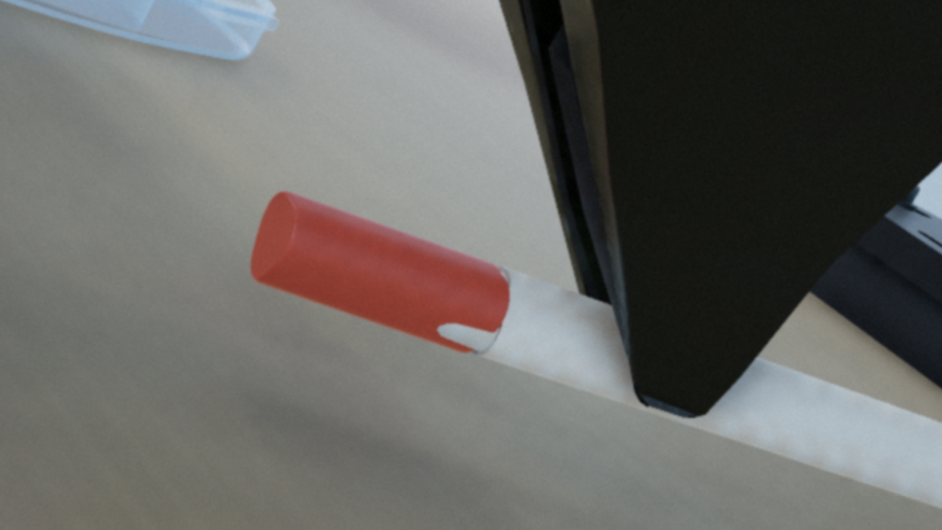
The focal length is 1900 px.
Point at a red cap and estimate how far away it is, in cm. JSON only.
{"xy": [456, 290], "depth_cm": 24.6}
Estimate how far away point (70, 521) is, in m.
0.181
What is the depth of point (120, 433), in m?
0.206
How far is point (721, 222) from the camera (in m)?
0.241
